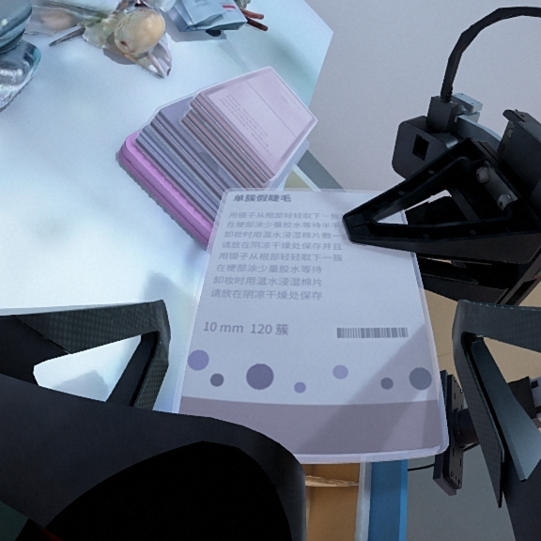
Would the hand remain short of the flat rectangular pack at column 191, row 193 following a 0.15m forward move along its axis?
nope

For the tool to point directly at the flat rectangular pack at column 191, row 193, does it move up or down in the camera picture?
up

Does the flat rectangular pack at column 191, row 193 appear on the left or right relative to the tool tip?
left

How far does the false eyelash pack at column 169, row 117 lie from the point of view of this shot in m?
about 0.166m

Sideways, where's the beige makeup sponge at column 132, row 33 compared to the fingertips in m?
0.142m left

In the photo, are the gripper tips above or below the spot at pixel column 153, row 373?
above

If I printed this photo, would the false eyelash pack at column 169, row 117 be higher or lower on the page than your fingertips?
higher

